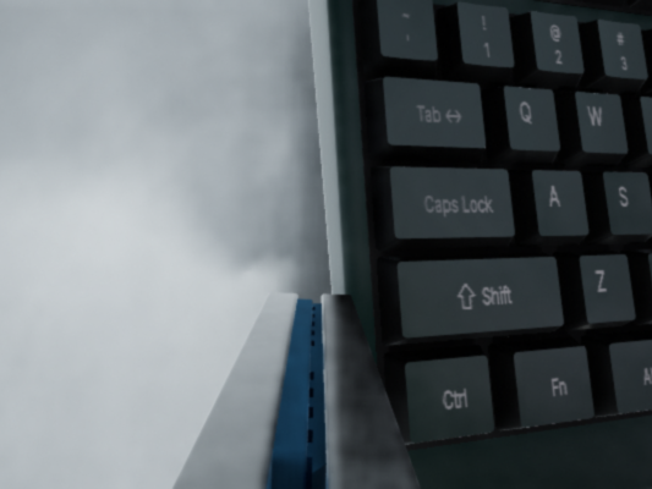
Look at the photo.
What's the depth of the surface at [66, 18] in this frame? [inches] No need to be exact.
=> About 5 inches
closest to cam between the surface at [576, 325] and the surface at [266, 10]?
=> The surface at [576, 325]
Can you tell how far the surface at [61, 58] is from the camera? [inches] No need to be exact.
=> About 5 inches
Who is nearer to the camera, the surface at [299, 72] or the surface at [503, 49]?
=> The surface at [503, 49]
